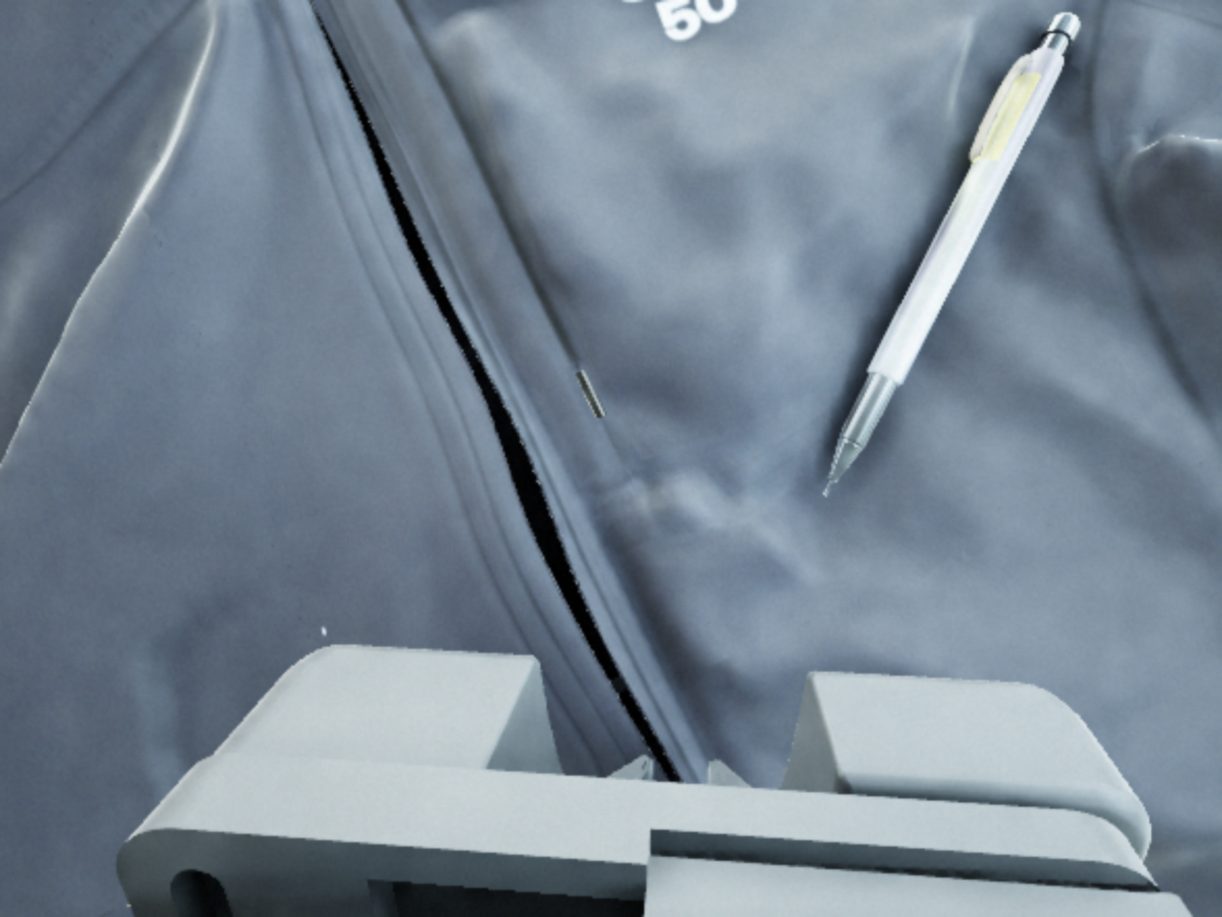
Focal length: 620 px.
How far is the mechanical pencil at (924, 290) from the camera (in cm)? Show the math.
Physical size ≈ 14.5 cm
Edges: (823, 493), (1063, 12)
Size in pixels = √((1063 - 823)² + (493 - 12)²) = 538 px
Depth = focal length · physical size / size in pixels = 620 · 14.5 / 538 = 16.7 cm
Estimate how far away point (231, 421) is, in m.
0.165
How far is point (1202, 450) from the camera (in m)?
0.159
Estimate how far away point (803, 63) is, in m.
0.167
